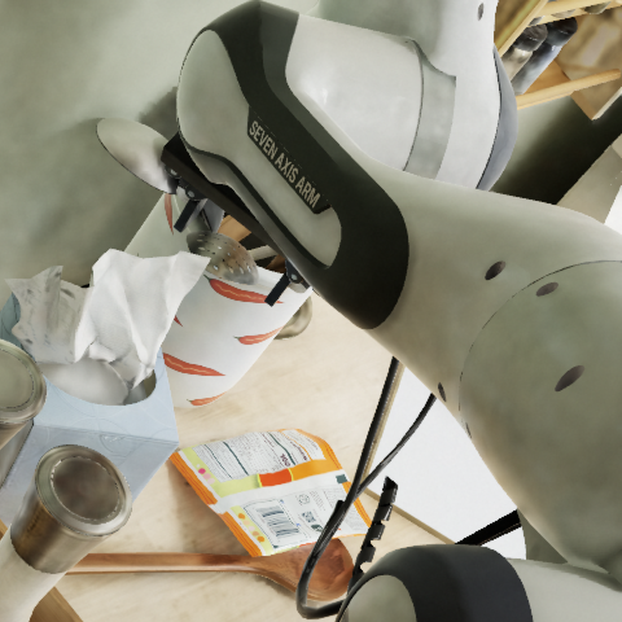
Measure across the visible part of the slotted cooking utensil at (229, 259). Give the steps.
Physical size ≈ 6.0 cm
Edges: (186, 238), (259, 274)
Apparent size = √((259 − 186)² + (274 − 238)²) = 81 px
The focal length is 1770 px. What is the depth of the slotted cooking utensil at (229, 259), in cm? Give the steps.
Distance = focal length × physical size ÷ apparent size = 1770 × 6.0 ÷ 81 = 131.1 cm
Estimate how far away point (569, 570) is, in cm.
66.5
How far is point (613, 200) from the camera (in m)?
1.859
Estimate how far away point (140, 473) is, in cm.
124.3
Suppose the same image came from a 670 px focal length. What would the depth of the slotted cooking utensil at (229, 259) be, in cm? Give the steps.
Distance = focal length × physical size ÷ apparent size = 670 × 6.0 ÷ 81 = 49.6 cm
